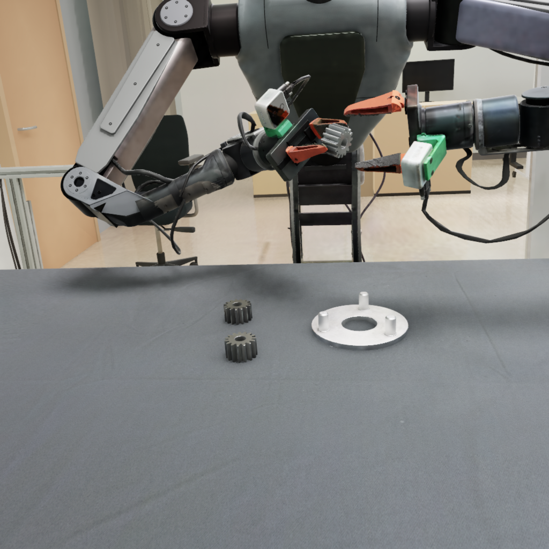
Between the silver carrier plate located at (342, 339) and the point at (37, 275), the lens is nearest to the silver carrier plate located at (342, 339).
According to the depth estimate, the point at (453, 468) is 52 cm from the camera.
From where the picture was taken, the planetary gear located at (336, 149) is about 77 cm away.
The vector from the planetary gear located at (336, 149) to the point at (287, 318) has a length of 26 cm.
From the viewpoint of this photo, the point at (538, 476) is 51 cm away.
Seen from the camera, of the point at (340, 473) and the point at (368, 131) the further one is the point at (368, 131).
